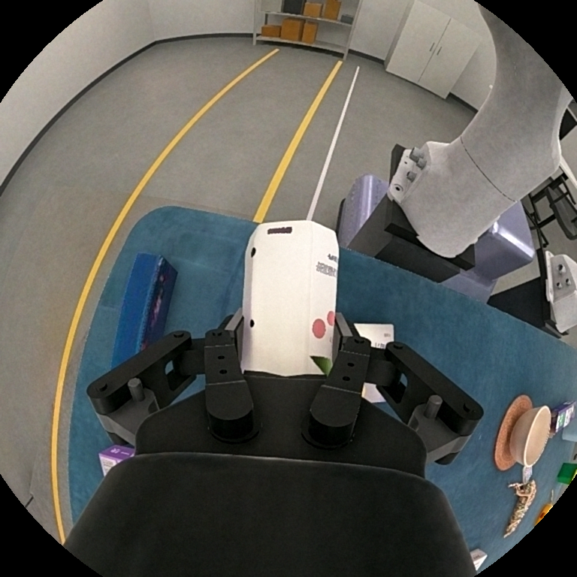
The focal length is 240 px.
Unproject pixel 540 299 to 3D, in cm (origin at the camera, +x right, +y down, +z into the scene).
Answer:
(64.5, 2.8, 35.5)

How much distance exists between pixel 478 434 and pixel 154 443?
442 mm

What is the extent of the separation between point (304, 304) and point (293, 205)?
1.12 m

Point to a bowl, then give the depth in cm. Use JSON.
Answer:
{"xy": [518, 424], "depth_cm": 22.4}

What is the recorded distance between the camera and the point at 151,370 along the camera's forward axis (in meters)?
0.08

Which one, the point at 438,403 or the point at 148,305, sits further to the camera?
the point at 148,305

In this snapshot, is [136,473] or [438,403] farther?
[438,403]

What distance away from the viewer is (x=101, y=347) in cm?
23.0

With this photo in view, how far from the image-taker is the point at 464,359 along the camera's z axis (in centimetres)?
27.5

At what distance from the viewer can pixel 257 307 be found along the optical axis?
4.81 inches

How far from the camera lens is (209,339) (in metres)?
0.10

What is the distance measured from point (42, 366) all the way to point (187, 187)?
4.399 ft

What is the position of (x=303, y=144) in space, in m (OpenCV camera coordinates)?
(0.092, -0.905, 1.297)

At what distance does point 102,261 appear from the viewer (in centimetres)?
96.2

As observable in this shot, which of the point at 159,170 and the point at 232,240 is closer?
the point at 232,240

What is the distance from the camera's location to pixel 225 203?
3.660 ft

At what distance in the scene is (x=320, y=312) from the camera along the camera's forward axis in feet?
0.40

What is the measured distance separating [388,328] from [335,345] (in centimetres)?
14.5
